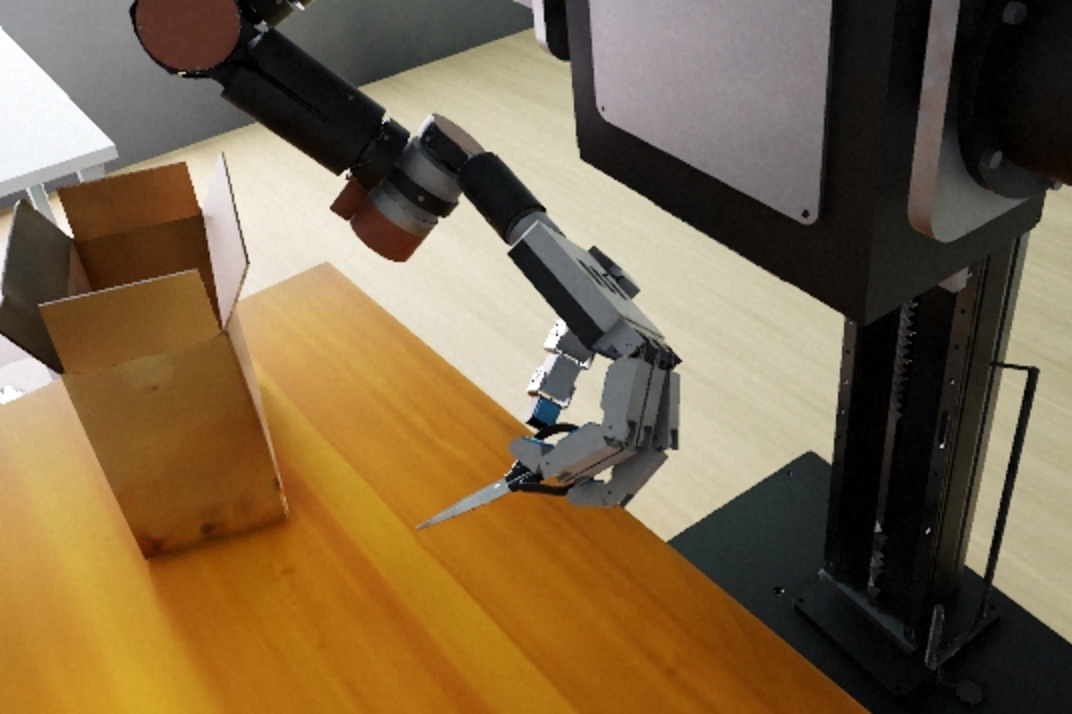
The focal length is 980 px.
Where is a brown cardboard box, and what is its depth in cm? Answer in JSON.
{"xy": [161, 285], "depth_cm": 76.1}
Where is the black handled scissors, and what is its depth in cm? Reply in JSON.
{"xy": [521, 483], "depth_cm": 81.2}
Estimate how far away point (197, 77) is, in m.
0.897
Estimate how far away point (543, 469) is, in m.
0.729
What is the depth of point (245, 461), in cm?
85.4
